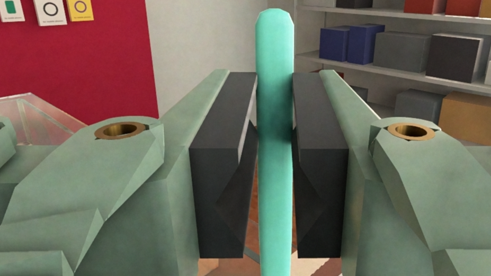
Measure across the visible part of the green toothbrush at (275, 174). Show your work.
Physical size ≈ 1.1 cm
Edge pixels: (257, 174), (292, 174)
Size in the image = 292 − 257 = 35 px
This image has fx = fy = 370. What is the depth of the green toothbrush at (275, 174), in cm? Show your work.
Depth = focal length × physical size / size in the image = 370 × 1.1 / 35 = 11.6 cm
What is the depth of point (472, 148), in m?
0.054
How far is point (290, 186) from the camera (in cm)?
11.4
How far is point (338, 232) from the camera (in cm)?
6.2
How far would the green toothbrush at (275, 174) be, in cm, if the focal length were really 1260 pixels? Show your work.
Depth = focal length × physical size / size in the image = 1260 × 1.1 / 35 = 39.6 cm
